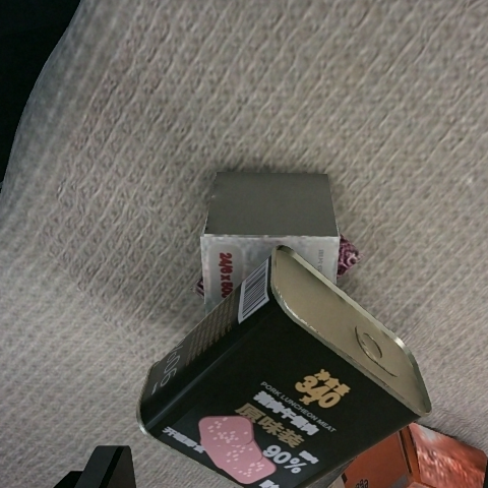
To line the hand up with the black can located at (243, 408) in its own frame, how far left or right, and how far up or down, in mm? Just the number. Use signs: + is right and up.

-24, -39

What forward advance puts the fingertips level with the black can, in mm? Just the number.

67

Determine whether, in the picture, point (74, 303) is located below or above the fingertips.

above

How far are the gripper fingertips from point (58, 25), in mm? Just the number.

316

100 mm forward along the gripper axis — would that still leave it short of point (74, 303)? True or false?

true

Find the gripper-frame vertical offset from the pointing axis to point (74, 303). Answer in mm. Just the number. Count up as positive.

-44

